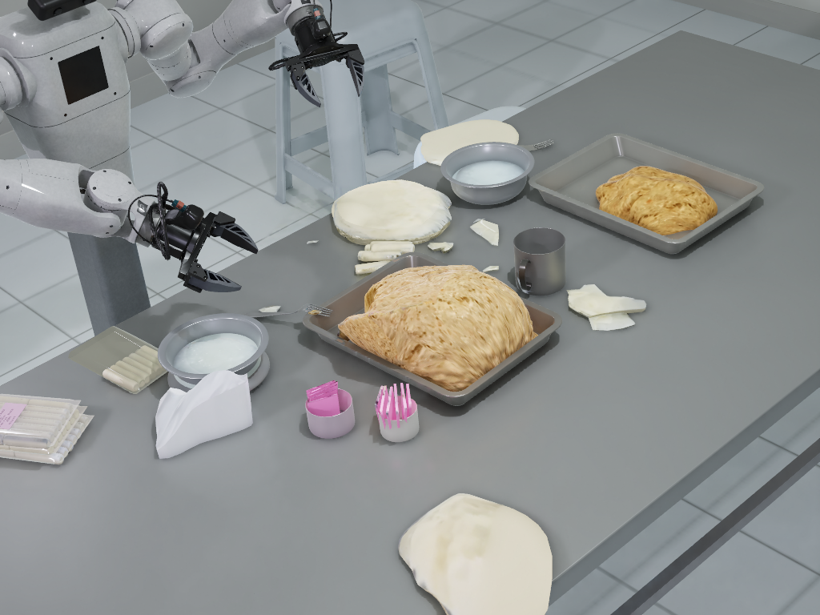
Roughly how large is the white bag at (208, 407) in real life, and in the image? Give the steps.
True size ≈ 16.4 cm
Endpoints: (156, 427), (249, 393)
Size in pixels = sqrt((249 - 156)^2 + (427 - 393)^2) = 99 px
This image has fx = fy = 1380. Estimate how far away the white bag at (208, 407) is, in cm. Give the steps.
Depth = focal length * true size / size in pixels = 1380 * 16.4 / 99 = 228.6 cm
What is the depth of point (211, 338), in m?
2.40
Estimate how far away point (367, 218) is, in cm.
269.0
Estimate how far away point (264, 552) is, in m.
1.99
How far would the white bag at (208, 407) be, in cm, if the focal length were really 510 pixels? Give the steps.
Depth = focal length * true size / size in pixels = 510 * 16.4 / 99 = 84.5 cm
